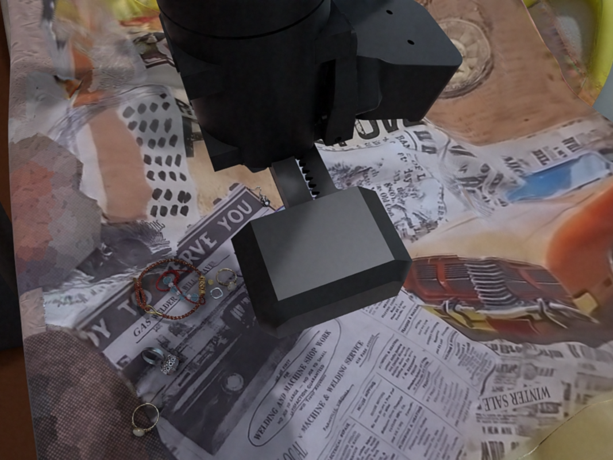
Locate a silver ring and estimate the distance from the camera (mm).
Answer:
(173, 361), 337 mm

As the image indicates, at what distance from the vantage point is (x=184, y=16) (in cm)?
12.4

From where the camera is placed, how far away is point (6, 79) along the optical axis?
3.875ft

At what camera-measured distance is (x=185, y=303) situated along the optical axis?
1.248 ft

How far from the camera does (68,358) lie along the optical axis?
0.318 metres

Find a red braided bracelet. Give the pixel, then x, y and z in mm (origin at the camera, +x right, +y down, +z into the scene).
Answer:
(139, 286), at (-142, 48, 365)

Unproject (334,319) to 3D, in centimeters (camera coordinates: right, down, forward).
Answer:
(2.7, 8.7, 42.4)

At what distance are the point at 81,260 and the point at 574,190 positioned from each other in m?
0.713

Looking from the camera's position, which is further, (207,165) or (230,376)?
(207,165)

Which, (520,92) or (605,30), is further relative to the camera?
(605,30)

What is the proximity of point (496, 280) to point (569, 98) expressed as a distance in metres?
0.527

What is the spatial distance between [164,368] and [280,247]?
0.229 meters

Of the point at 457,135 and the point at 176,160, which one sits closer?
the point at 176,160

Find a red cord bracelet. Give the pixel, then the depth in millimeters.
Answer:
(176,288), 378 millimeters

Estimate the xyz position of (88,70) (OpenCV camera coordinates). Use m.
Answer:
(-0.248, -0.181, 0.485)

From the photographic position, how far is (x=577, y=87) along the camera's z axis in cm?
136.0

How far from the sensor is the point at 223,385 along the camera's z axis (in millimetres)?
347

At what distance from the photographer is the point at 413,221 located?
1.632ft

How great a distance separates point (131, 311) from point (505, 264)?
0.435 m

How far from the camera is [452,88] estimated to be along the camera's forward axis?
69.8 cm
